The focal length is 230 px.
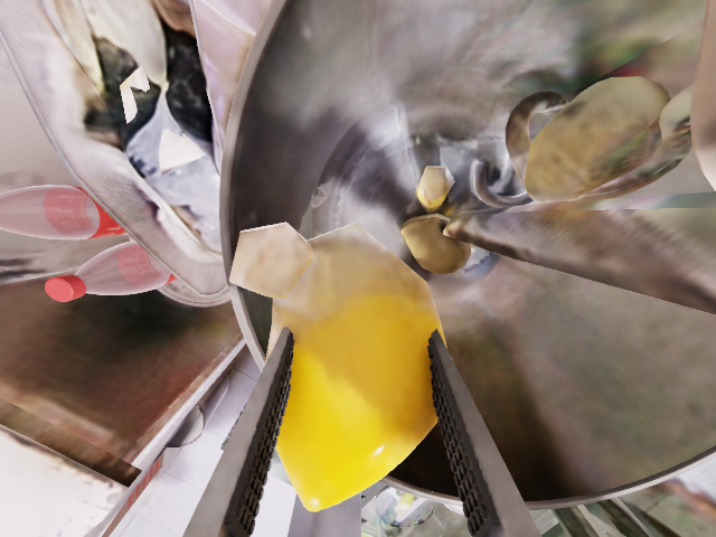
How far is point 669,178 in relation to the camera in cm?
26.7

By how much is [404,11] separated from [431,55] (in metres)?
0.11

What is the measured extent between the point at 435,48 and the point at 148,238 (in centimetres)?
39.7

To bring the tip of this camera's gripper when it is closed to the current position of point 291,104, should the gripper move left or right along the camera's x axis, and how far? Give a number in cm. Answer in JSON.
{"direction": "left", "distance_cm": 5.3}

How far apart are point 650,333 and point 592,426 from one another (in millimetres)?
132

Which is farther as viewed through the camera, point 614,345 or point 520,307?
point 520,307

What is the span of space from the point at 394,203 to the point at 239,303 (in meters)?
0.35

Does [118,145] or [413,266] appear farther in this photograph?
[413,266]

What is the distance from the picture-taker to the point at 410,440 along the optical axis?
0.332ft

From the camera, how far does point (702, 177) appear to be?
243mm

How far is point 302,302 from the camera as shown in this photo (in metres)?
0.13

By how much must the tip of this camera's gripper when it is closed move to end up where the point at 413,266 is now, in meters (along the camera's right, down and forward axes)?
(0.113, -0.042, 0.337)

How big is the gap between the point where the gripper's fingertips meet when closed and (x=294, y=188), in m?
0.21

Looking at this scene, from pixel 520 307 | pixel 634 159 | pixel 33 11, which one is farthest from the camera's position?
pixel 520 307

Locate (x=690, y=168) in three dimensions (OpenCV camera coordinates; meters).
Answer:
(0.361, -0.109, 0.249)

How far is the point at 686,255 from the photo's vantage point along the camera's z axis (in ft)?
0.34

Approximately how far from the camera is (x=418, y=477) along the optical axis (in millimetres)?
215

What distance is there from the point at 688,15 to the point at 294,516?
40.44 inches

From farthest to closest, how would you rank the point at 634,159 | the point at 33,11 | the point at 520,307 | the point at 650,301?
the point at 520,307, the point at 650,301, the point at 33,11, the point at 634,159

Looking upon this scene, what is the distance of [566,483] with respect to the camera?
0.722ft

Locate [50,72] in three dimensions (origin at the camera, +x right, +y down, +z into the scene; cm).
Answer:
(-27.7, -17.7, 20.6)

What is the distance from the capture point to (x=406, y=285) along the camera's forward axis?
13.0 cm

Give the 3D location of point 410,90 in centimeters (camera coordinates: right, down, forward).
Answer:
(8.3, -28.5, 36.6)

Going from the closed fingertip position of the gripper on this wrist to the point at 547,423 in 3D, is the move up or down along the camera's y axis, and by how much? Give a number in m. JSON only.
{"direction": "down", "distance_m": 0.146}

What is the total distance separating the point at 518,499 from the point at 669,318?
1.210 ft

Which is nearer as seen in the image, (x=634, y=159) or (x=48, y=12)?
(x=634, y=159)

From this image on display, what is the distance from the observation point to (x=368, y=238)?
14.6 cm
